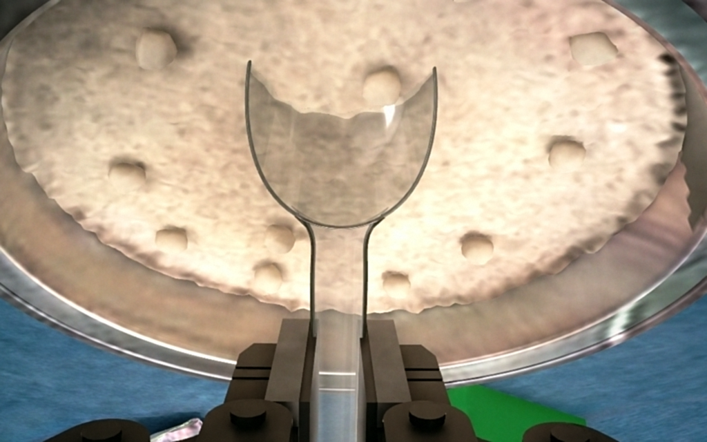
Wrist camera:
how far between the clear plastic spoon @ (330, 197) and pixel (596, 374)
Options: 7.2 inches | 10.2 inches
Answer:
7.2 inches
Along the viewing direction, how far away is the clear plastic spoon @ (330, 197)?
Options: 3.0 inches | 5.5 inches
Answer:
5.5 inches
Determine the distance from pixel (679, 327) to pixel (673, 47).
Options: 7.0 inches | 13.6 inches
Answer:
7.0 inches
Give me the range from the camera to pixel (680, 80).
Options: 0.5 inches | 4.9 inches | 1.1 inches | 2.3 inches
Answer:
4.9 inches
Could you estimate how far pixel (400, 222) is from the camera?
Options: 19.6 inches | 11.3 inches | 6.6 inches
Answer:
6.6 inches
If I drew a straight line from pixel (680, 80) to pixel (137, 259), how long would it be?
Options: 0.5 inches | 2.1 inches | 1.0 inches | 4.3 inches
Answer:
4.3 inches
